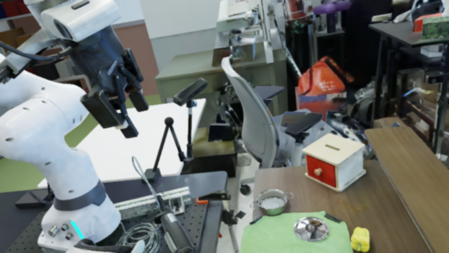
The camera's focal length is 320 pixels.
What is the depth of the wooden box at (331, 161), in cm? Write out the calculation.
Actual size ≈ 22.5 cm
Endpoints: (304, 153), (365, 172)
Size in pixels = √((365 − 304)² + (172 − 153)²) = 64 px
Distance = focal length × actual size / size in pixels = 320 × 22.5 / 64 = 112.5 cm
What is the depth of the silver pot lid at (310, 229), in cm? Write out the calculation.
Actual size ≈ 9.7 cm
Endpoints: (294, 229), (329, 229)
Size in pixels = 329 − 294 = 35 px
Distance = focal length × actual size / size in pixels = 320 × 9.7 / 35 = 88.7 cm
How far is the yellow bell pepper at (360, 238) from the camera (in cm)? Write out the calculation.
Actual size ≈ 5.7 cm
Endpoints: (360, 227), (360, 250)
Size in pixels = 250 − 227 = 23 px
Distance = focal length × actual size / size in pixels = 320 × 5.7 / 23 = 79.3 cm
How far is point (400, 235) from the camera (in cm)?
84.3
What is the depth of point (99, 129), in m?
1.853
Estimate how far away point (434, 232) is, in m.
0.676
